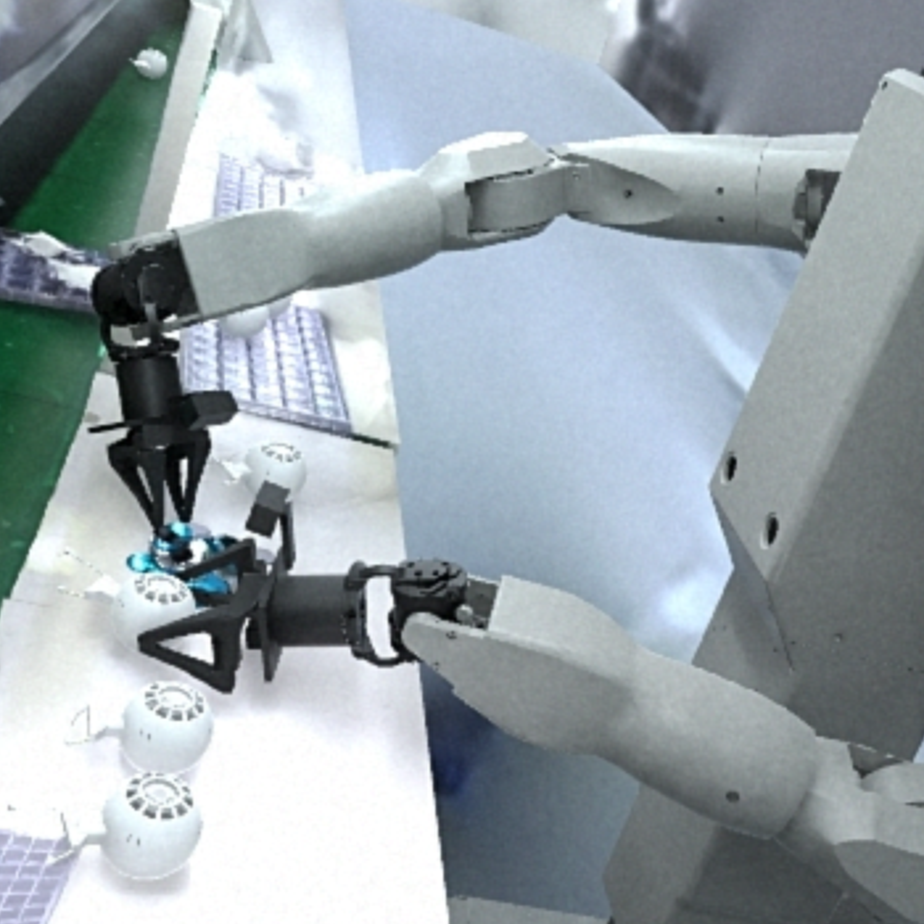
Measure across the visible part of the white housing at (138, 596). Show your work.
Physical size ≈ 5.6 cm
Edges: (110, 623), (164, 572)
Size in the image = √((164 - 110)² + (623 - 572)²) = 74 px
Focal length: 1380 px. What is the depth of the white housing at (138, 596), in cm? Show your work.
Depth = focal length · physical size / size in the image = 1380 · 5.6 / 74 = 104.4 cm
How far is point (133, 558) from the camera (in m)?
1.209
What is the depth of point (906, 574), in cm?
117.8
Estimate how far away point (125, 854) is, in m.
0.851
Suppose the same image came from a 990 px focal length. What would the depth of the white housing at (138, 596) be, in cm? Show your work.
Depth = focal length · physical size / size in the image = 990 · 5.6 / 74 = 74.9 cm
